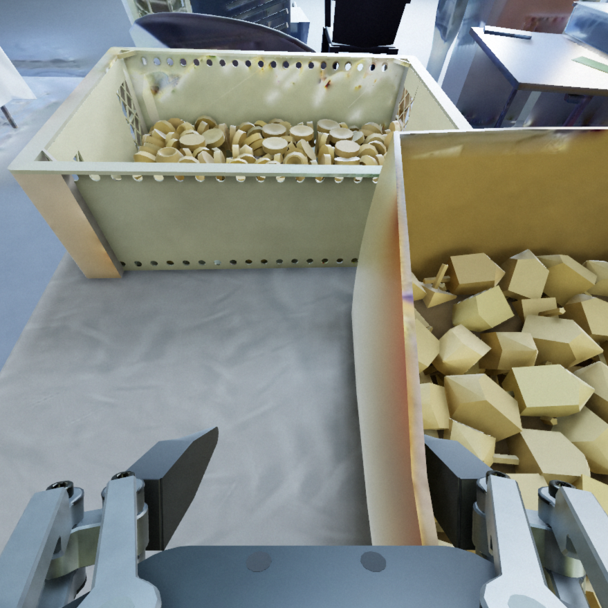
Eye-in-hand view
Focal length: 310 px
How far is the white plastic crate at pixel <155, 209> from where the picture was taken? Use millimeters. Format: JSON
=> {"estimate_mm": 323}
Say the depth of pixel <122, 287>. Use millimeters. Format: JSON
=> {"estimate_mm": 368}
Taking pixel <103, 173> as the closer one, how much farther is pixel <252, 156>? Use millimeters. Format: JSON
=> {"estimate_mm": 183}
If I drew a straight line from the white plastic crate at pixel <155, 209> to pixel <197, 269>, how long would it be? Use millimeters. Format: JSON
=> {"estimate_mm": 89}
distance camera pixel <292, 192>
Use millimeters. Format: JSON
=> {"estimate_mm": 320}
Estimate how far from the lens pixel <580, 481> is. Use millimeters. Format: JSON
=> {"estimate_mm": 185}
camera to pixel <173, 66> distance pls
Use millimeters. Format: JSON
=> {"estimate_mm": 483}
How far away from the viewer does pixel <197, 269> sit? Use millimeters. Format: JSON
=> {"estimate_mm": 391}
